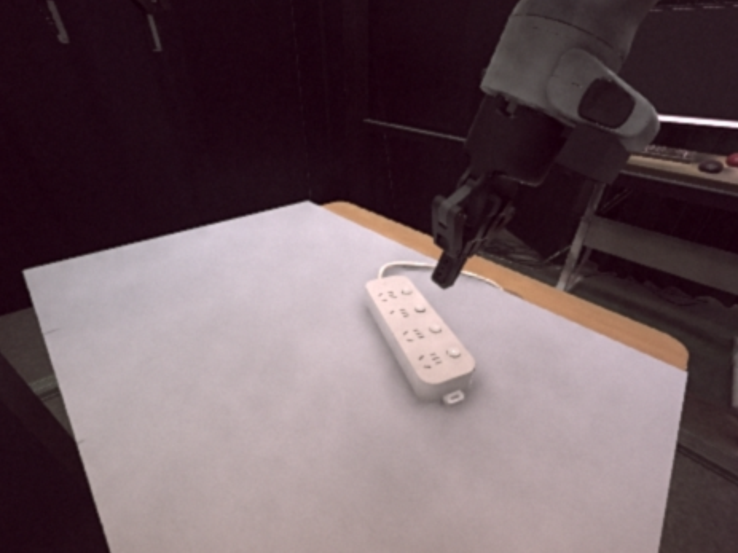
How far apart are the white power strip at (421,345) and point (713,509) in real space, point to point?
A) 0.65 m
B) 1.17 m
Answer: B) 1.17 m
How far apart are point (455,43) and point (13,15) in real space, point to point?
A) 1.63 m
B) 0.74 m
Answer: A) 1.63 m
How far apart are point (667,249) and point (131,113) in real space, point to point?
A) 1.62 m
B) 2.36 m
C) 5.05 m
D) 3.45 m
Answer: B) 2.36 m
How far apart are point (579,35) and point (333,107) in real space, point to point?
A) 1.92 m
B) 0.42 m
C) 0.90 m
Answer: A) 1.92 m
